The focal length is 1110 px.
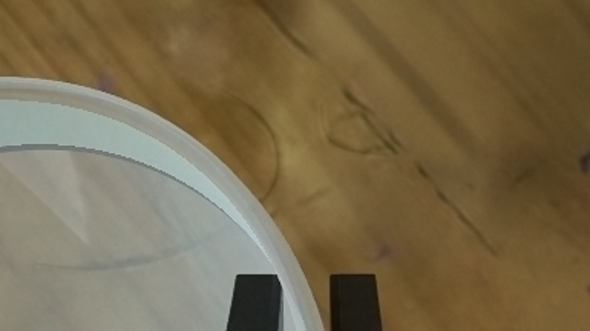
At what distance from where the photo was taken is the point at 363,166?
1.127 feet

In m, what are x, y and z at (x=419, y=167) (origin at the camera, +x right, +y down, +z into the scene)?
(0.038, 0.001, 0.340)

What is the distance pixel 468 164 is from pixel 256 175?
0.067 m

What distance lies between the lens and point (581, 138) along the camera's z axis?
327mm

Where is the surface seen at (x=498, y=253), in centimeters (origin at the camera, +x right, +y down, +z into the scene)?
(6.3, 2.7, 34.0)

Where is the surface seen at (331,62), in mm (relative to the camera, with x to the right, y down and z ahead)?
(11, -32, 339)

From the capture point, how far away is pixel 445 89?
0.333 metres

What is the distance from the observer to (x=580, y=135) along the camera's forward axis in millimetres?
327

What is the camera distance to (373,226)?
1.138 feet

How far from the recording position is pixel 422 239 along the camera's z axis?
13.55 inches

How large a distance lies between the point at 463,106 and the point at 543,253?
0.169 feet

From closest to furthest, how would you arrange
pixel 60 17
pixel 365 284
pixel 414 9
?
pixel 365 284, pixel 414 9, pixel 60 17

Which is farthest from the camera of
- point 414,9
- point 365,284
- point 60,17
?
point 60,17

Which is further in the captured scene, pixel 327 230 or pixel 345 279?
pixel 327 230

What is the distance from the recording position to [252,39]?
343mm

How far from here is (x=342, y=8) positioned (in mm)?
335

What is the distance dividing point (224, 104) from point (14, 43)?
0.072 metres

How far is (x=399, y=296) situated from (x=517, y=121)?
0.220 ft

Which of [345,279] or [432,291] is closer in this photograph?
[345,279]

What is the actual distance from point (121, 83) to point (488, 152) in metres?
0.118

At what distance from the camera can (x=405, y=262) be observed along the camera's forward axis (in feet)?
1.138

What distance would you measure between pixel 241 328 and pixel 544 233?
0.695 ft

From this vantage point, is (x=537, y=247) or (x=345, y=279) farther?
(x=537, y=247)
